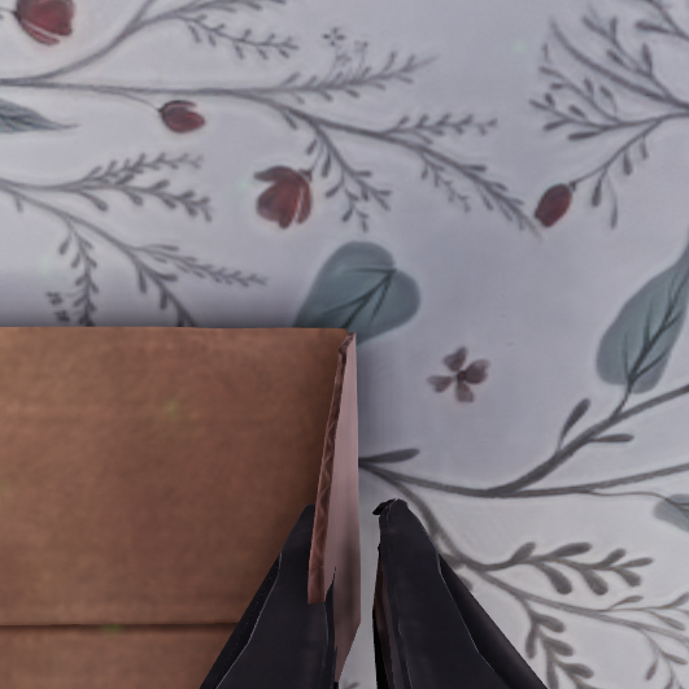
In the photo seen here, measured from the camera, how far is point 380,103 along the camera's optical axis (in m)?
0.107

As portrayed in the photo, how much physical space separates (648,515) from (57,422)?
0.115 metres

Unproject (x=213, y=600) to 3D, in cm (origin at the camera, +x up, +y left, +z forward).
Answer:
(-4.3, 2.2, 9.3)

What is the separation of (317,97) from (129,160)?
0.125 feet

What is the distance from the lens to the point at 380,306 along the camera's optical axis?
0.111 m

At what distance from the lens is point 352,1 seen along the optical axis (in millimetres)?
106

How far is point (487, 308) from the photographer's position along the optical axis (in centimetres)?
11.1

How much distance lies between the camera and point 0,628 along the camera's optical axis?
0.092 meters

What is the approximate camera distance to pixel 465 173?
10.9 centimetres

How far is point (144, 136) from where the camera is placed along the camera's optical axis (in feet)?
0.352

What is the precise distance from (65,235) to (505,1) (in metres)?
0.095

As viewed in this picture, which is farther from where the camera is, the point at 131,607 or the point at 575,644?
the point at 575,644

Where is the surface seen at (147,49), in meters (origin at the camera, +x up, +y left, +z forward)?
(0.056, 0.037, 0.106)

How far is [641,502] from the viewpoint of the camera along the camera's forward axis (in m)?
0.115

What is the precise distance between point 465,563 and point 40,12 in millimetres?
136

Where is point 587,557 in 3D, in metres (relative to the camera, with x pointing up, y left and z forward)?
(-0.044, -0.050, 0.116)

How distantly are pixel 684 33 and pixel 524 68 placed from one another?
0.031m

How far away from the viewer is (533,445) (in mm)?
113

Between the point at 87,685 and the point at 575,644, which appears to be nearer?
the point at 87,685

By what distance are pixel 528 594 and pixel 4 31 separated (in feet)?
0.498
